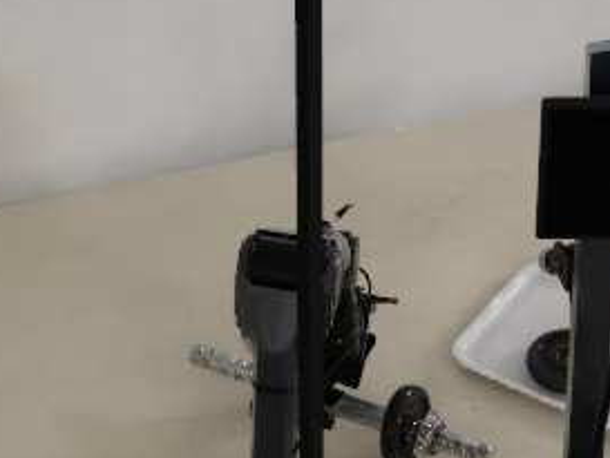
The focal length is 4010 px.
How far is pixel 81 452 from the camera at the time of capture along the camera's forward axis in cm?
428.7

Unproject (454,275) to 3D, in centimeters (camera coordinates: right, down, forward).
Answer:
(16.8, 5.3, 449.3)

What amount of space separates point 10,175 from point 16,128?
6.7 cm

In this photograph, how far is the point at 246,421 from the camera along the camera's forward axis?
4321 mm

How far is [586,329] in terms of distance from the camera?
3812mm

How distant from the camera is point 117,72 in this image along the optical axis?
4508mm

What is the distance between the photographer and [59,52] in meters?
4.465

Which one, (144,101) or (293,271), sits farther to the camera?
(144,101)

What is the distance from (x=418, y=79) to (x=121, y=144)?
1.169 feet

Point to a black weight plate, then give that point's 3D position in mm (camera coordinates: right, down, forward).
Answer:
(396, 432), at (96, 213, 4208)

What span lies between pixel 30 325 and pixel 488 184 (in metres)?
0.565

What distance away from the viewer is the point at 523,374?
14.327ft

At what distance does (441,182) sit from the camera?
4.613 metres

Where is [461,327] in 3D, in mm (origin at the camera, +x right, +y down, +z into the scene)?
(173, 109, 4430)

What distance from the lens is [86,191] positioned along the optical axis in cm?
460.4

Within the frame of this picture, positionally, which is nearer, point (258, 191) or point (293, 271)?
point (293, 271)

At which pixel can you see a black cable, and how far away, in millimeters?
[597, 447], 3877 millimeters

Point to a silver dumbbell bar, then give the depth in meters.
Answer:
(240, 371), 4.299 meters

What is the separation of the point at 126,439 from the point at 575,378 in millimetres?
642
